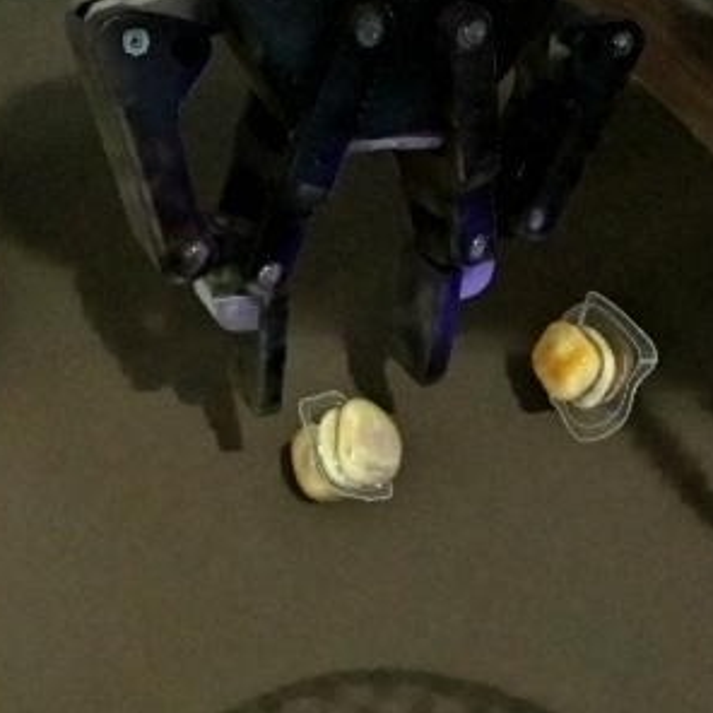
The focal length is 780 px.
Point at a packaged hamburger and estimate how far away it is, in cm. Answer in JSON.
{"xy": [603, 362], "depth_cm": 23.6}
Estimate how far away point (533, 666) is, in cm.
21.0
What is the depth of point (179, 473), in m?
0.256
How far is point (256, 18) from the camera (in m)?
0.155
